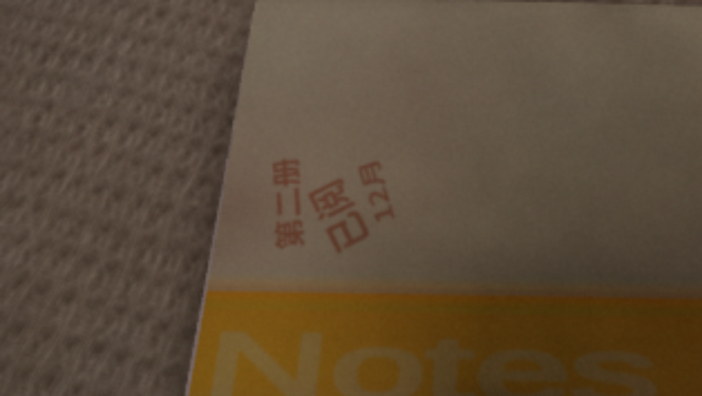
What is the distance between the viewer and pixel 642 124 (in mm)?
180

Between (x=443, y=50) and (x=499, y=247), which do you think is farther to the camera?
(x=443, y=50)

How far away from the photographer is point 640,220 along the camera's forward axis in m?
0.168

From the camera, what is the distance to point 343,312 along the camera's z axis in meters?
0.177

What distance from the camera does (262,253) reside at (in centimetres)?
18.9

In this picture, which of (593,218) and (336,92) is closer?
(593,218)

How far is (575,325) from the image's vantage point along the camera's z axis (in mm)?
160

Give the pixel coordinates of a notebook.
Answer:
(361, 218)

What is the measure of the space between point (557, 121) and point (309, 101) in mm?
80

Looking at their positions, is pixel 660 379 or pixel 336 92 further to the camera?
pixel 336 92

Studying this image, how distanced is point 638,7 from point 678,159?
58mm

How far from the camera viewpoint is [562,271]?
0.167m

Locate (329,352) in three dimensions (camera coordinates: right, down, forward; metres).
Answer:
(-0.004, 0.043, 0.173)

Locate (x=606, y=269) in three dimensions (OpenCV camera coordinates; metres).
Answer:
(0.075, 0.020, 0.164)

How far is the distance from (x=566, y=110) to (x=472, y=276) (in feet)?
0.205

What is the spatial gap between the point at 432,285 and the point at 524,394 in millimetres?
40

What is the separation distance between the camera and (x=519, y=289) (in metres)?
0.168

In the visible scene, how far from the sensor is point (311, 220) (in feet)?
0.624
